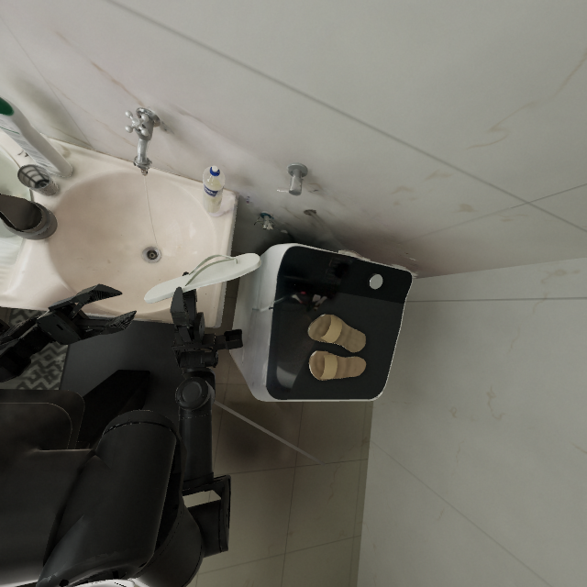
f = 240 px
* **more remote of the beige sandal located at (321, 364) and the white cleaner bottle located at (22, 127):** the beige sandal
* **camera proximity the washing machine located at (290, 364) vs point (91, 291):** point (91, 291)
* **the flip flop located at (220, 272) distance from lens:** 51.0 centimetres
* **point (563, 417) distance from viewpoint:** 101.5 centimetres
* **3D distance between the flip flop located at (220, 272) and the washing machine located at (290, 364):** 49.9 centimetres
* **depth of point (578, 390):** 98.8 centimetres
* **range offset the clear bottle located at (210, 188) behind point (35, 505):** 46.3 centimetres
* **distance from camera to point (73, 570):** 19.0 centimetres
